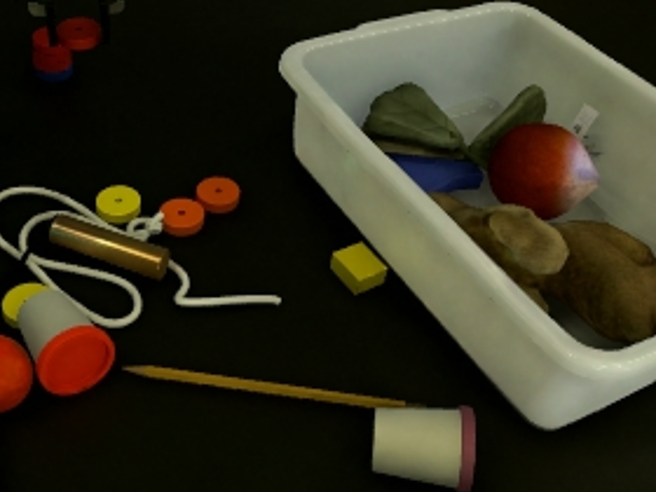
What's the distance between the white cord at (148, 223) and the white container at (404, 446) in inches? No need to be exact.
10 in

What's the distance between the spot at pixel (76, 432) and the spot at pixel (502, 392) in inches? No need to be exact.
11 in

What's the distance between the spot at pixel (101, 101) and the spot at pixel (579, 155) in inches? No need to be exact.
16 in

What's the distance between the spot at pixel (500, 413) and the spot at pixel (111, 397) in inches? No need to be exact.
10 in

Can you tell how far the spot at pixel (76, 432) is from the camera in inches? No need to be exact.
19 in

